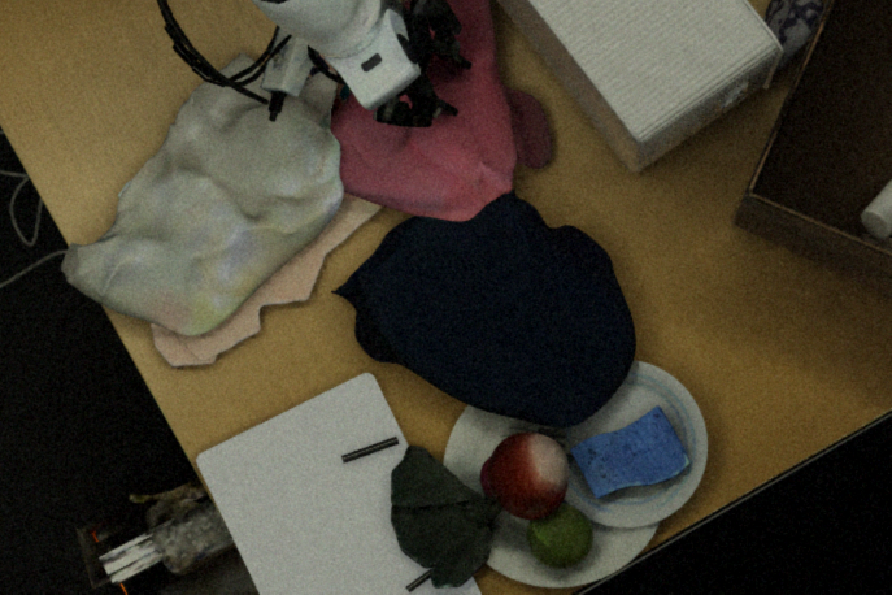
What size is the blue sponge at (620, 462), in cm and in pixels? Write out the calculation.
Physical span ≈ 10.1 cm
Edge pixels: (585, 479), (677, 436)
Span in the image = sqrt((677 - 585)^2 + (479 - 436)^2) = 102 px
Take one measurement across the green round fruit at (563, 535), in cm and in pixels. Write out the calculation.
Physical span ≈ 6.6 cm
Edge pixels: (531, 553), (590, 522)
Span in the image = sqrt((590 - 531)^2 + (553 - 522)^2) = 67 px
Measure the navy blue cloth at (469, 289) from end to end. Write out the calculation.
Physical span ≈ 28.3 cm
Edge pixels: (384, 236), (620, 384)
Span in the image = sqrt((620 - 384)^2 + (384 - 236)^2) = 279 px
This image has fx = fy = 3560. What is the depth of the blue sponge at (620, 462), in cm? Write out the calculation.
Distance = focal length * physical span / span in the image = 3560 * 10.1 / 102 = 352.5 cm
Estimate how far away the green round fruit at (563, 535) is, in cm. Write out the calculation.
Distance = focal length * physical span / span in the image = 3560 * 6.6 / 67 = 350.7 cm
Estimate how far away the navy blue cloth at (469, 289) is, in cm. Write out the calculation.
Distance = focal length * physical span / span in the image = 3560 * 28.3 / 279 = 361.1 cm
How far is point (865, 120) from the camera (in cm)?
351.1
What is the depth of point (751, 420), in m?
3.562
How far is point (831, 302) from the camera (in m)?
3.573
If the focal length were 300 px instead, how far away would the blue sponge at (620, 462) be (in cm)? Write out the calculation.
Distance = focal length * physical span / span in the image = 300 * 10.1 / 102 = 29.7 cm
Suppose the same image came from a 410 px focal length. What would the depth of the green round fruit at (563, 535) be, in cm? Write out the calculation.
Distance = focal length * physical span / span in the image = 410 * 6.6 / 67 = 40.4 cm
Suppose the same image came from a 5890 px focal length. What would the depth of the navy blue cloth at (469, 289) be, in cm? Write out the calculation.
Distance = focal length * physical span / span in the image = 5890 * 28.3 / 279 = 597.4 cm
